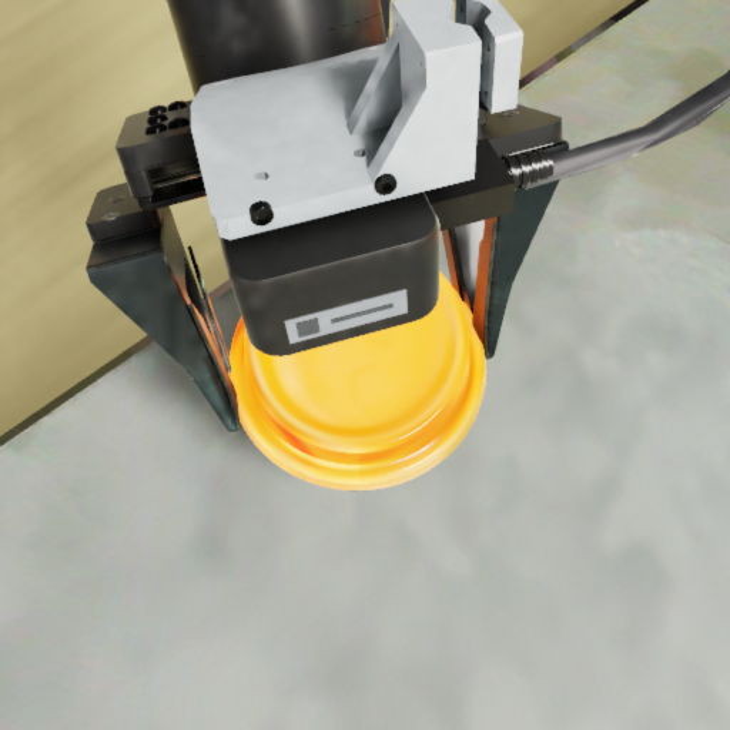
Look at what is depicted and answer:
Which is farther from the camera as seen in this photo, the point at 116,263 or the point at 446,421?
the point at 446,421

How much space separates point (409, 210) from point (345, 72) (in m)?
0.041

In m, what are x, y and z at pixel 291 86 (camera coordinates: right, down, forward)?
(-0.016, -0.060, 0.167)

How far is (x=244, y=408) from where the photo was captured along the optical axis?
0.256 metres

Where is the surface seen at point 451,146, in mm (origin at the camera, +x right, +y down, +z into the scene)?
(16, -41, 143)

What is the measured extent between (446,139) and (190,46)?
9.5 centimetres

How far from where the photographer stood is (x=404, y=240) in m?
0.145

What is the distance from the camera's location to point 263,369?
0.247 meters

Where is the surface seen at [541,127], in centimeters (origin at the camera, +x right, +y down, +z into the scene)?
(4.8, -6.5, 20.9)

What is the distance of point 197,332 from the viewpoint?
0.223 meters

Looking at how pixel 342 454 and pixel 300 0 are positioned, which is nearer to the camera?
pixel 300 0

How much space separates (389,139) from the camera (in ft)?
0.461

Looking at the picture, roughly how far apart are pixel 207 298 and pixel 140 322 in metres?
0.046

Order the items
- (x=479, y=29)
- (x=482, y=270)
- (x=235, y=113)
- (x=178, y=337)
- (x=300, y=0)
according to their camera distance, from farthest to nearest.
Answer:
(x=482, y=270), (x=178, y=337), (x=300, y=0), (x=235, y=113), (x=479, y=29)

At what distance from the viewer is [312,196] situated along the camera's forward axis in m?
0.144

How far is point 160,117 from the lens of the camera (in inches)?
8.50

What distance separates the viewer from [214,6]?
189 millimetres

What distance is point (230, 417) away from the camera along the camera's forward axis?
25.3 centimetres

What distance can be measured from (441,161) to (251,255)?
0.040 m

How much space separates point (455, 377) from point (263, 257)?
0.114m

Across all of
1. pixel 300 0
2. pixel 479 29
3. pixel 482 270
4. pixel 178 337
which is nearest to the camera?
pixel 479 29

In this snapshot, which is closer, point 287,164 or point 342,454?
point 287,164

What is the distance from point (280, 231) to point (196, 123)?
33 mm
